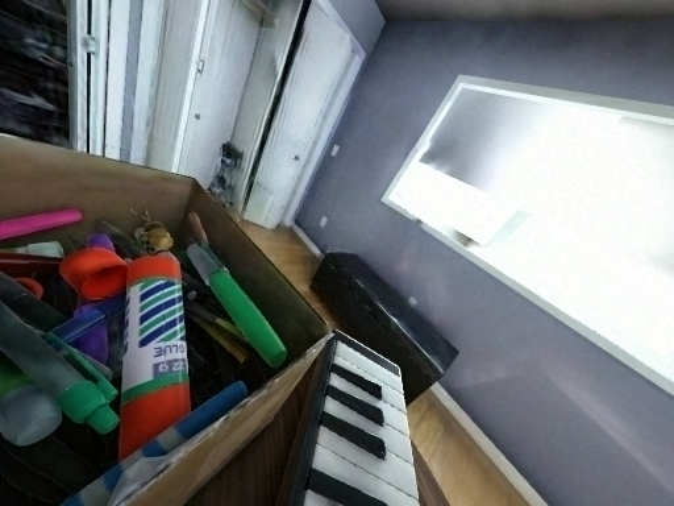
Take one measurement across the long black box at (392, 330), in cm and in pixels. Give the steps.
Real size ≈ 119.5 cm
Opposite edges: (327, 251), (435, 382)
Apparent size = √((435 - 327)² + (382 - 251)²) = 170 px
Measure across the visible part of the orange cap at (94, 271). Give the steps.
Real size ≈ 3.2 cm
Opposite edges: (94, 247), (94, 299)
Apparent size = 299 - 247 = 52 px
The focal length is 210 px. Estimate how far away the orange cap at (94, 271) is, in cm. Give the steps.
Distance from the camera = focal length · real size / apparent size = 210 · 3.2 / 52 = 12.9 cm
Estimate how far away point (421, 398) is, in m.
1.546
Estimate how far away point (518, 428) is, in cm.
132.7
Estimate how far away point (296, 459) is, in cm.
13.2
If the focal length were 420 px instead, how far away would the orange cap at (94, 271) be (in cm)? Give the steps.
Distance from the camera = focal length · real size / apparent size = 420 · 3.2 / 52 = 25.8 cm
